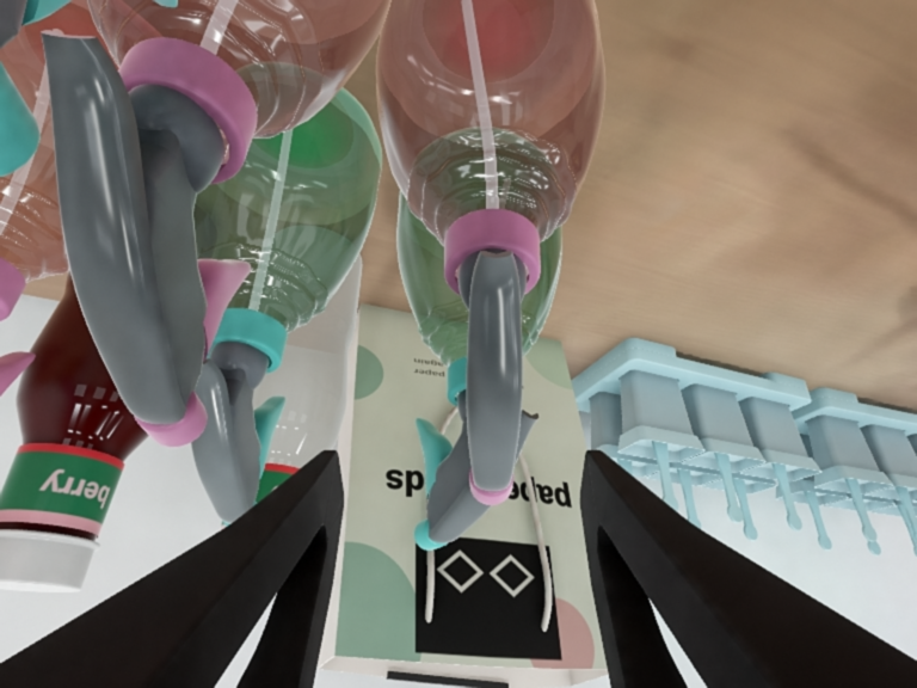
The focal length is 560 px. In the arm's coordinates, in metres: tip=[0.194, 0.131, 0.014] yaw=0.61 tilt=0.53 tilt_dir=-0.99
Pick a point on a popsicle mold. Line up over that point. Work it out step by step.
Popsicle mold: pixel (660, 393)
Spot straight below the gripper: (467, 147)
Gap right in the picture ≈ 0.160 m
Gap up in the picture ≈ -0.307 m
Picture right, in the arm's axes = (cos(yaw), sin(yaw)) = (cos(0.61), sin(0.61)) = (0.820, 0.573)
Picture up, in the arm's axes = (-sin(yaw), cos(yaw)) = (-0.573, 0.820)
Move = gap right × picture right + gap up × picture up = 0.160 × (0.820, 0.573) + (-0.307) × (-0.573, 0.820) = (0.307, -0.160) m
Goal = tip + move = (0.194, 0.131) + (0.307, -0.160) = (0.501, -0.029) m
Distance to move = √(0.307² + (-0.160)²) = 0.346 m
Lined up already (within 0.02 m)? 0.346 ≥ 0.02, so no
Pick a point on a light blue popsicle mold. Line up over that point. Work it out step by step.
Light blue popsicle mold: pixel (745, 384)
Spot straight below the gripper: (467, 147)
Gap right in the picture ≈ 0.241 m
Gap up in the picture ≈ -0.324 m
Picture right, in the arm's axes = (cos(yaw), sin(yaw)) = (cos(0.61), sin(0.61)) = (0.820, 0.573)
Picture up, in the arm's axes = (-sin(yaw), cos(yaw)) = (-0.573, 0.820)
Move = gap right × picture right + gap up × picture up = 0.241 × (0.820, 0.573) + (-0.324) × (-0.573, 0.820) = (0.383, -0.128) m
Goal = tip + move = (0.194, 0.131) + (0.383, -0.128) = (0.577, 0.003) m
Distance to move = √(0.383² + (-0.128)²) = 0.404 m
Lined up already (within 0.02 m)? 0.404 ≥ 0.02, so no
